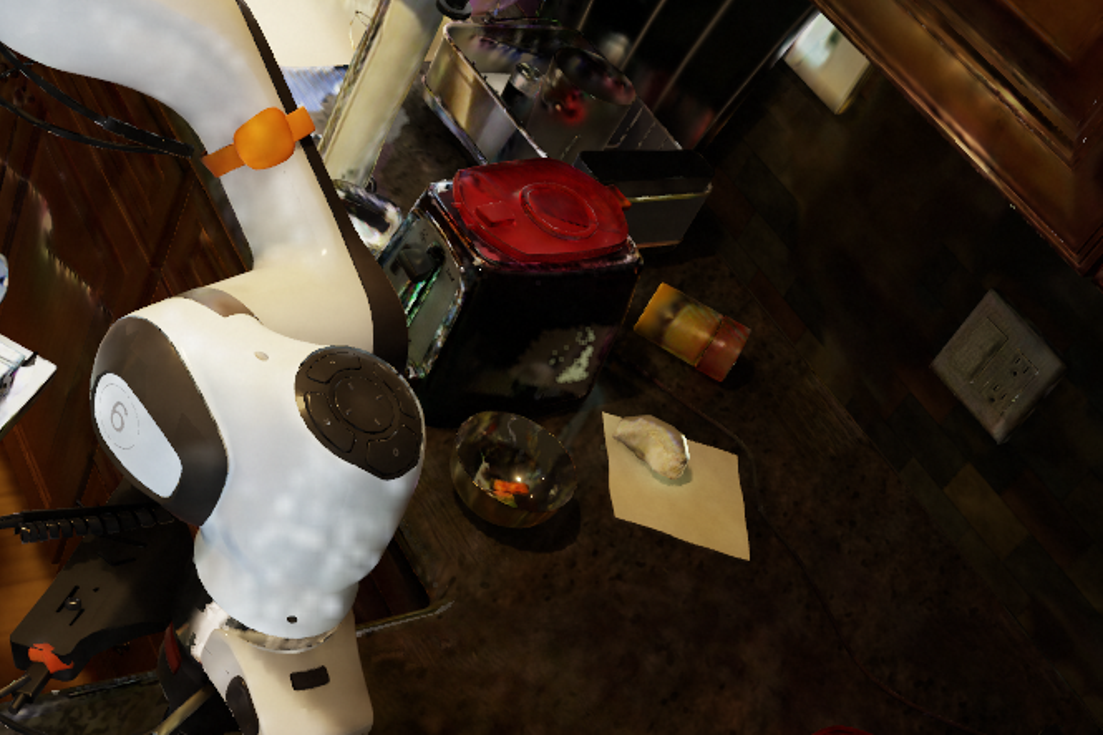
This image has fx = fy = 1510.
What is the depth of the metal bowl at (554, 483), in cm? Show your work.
Real size ≈ 12.3 cm
Opposite edges: (462, 423), (553, 514)
Apparent size = √((553 − 462)² + (514 − 423)²) = 129 px
Depth = focal length × real size / apparent size = 1510 × 12.3 / 129 = 144.0 cm
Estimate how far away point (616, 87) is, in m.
1.84
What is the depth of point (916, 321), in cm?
166.5
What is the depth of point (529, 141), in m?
1.69
